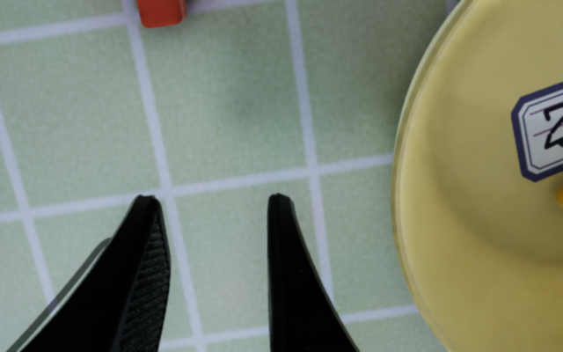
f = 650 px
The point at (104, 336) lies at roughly 0.102 metres from the camera.
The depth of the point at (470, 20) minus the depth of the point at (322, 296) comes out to 0.047 metres.
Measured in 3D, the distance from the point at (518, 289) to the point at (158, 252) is 0.099 metres.
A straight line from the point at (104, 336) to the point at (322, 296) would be 0.036 metres long.
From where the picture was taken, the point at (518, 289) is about 0.175 metres away.
